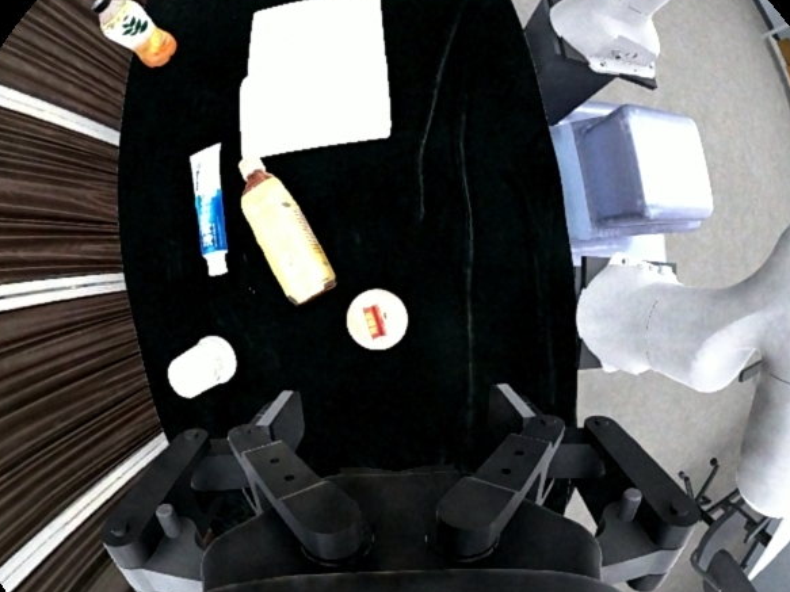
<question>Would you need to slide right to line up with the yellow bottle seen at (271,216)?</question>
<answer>no</answer>
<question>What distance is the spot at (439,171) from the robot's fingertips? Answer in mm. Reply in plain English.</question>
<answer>The spot at (439,171) is 357 millimeters away.</answer>
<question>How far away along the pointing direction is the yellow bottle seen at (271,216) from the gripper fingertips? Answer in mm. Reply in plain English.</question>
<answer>240 millimeters.</answer>
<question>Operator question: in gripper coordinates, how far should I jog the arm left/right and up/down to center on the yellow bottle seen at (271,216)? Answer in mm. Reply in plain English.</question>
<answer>It's 145 millimeters left and 124 millimeters up in the gripper's frame.</answer>
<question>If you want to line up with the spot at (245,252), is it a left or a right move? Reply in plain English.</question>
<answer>Looks like left.</answer>
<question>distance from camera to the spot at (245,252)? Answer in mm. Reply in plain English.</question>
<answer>426 millimeters from the camera.</answer>
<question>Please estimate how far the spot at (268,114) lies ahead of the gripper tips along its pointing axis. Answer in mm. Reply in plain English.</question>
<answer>Looks like 272 millimeters.</answer>
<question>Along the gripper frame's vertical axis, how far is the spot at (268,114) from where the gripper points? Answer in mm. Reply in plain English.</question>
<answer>In the end effector's frame, the vertical correction needed to align with the spot at (268,114) is 275 millimeters up.</answer>
